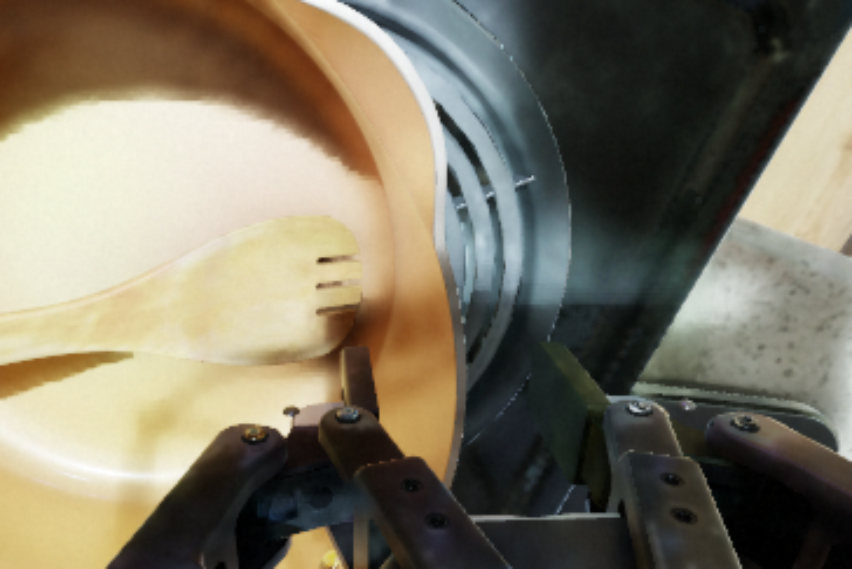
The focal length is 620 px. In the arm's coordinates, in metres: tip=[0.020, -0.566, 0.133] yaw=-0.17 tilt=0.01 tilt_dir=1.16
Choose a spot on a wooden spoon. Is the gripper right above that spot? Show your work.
Wooden spoon: at (258, 307)
Going straight down, the gripper lands at: (404, 271)
Gap right in the image: about -0.059 m
Gap up in the image: about -0.004 m
Image right, in the arm's axes = (cos(yaw), sin(yaw)) = (cos(-0.17), sin(-0.17)) = (0.986, -0.169)
Image up, in the arm's axes = (-sin(yaw), cos(yaw)) = (0.169, 0.986)
Move = gap right * image right + gap up * image up = -0.059 * (0.986, -0.169) + (-0.004) * (0.169, 0.986) = (-0.059, 0.006) m
Target = tip + move = (0.020, -0.566) + (-0.059, 0.006) = (-0.039, -0.560) m
Length of the move = sqrt((-0.059)^2 + 0.006^2) = 0.059 m
Lined up (within 0.02 m)? 0.059 >= 0.02, so no
